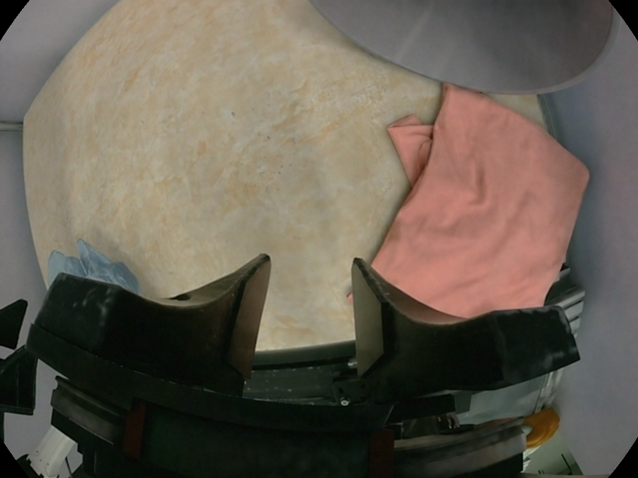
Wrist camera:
the surface at <290, 20>–the surface at <447, 268> distance: 342 mm
the surface at <265, 281> observed depth: 134 mm
more distant: the surface at <290, 20> or the surface at <109, 101>: the surface at <109, 101>
closest to lens, the surface at <151, 127> or the surface at <447, 268>: the surface at <447, 268>
camera range to the surface at <209, 92>: 269 mm
camera depth of the surface at <139, 282>: 343 mm
the surface at <209, 92> ↔ the surface at <265, 281> distance: 270 mm
3D distance between the surface at <139, 282> and the surface at <109, 101>: 313 mm
